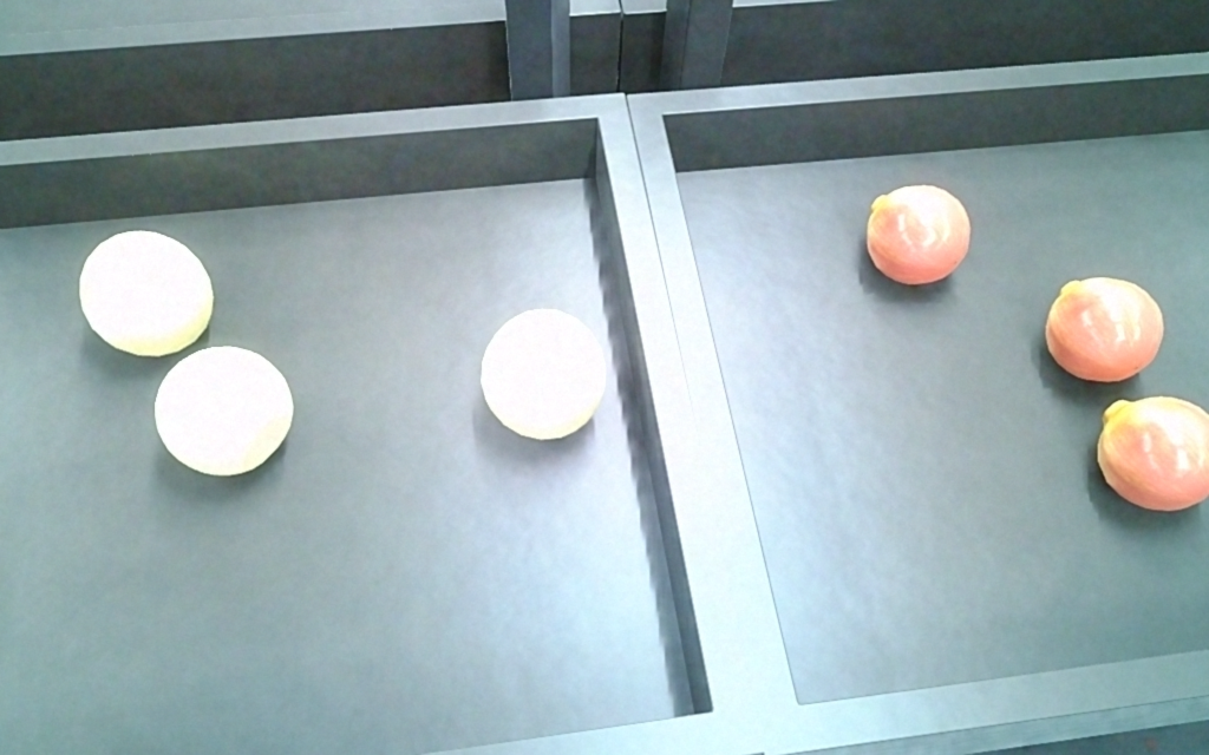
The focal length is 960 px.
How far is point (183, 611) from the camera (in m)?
0.603
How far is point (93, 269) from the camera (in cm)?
63.9
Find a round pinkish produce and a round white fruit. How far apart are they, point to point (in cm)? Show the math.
Round pinkish produce: at (1156, 450), depth ≈ 60.8 cm
Round white fruit: at (544, 353), depth ≈ 61.4 cm
Difference in the image plane ≈ 39.3 cm
Depth difference = 61.4 - 60.8 = 0.6 cm
Straight-line distance = sqrt(difference in the image plane^2 + depth difference^2) = sqrt(39.3^2 + 0.6^2) = 39.3 cm
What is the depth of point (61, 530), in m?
0.629
